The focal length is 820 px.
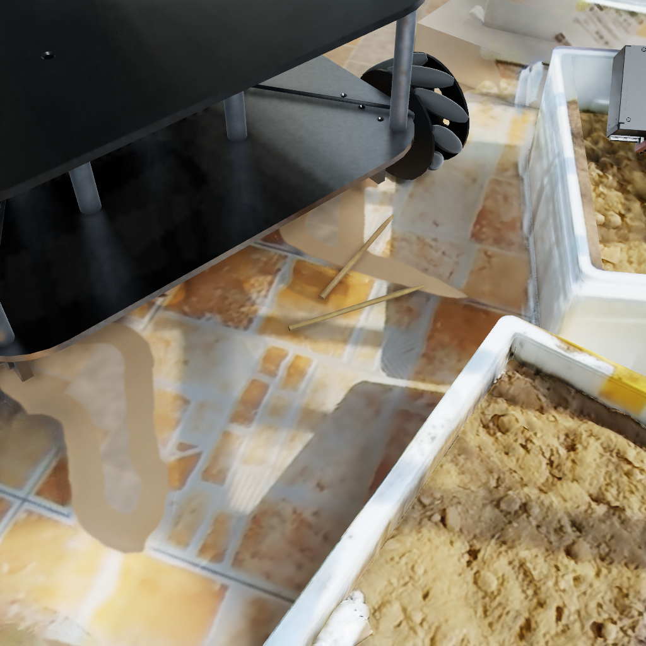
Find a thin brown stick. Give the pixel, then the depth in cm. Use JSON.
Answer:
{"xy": [323, 317], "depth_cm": 92.0}

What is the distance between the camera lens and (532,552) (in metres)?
0.638

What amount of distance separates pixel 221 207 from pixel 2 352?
0.259 meters

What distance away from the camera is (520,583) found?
2.042 feet

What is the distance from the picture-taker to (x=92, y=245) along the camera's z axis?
0.806m

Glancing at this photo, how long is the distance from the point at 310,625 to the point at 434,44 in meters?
0.923

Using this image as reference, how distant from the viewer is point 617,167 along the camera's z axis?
946 millimetres

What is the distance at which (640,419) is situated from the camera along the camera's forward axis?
71.9 cm

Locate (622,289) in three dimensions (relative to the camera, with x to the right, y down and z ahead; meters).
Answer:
(0.264, -0.030, 0.722)

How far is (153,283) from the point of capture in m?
0.772

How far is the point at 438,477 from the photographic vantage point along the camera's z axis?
2.239 feet

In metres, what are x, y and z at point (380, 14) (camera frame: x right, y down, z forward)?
(0.053, -0.286, 0.761)

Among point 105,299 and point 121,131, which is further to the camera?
point 105,299

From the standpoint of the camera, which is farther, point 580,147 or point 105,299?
point 580,147

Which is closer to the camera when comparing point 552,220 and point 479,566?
point 479,566

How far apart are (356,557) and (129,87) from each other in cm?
41.9

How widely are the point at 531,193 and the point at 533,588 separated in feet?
1.902

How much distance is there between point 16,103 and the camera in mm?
666
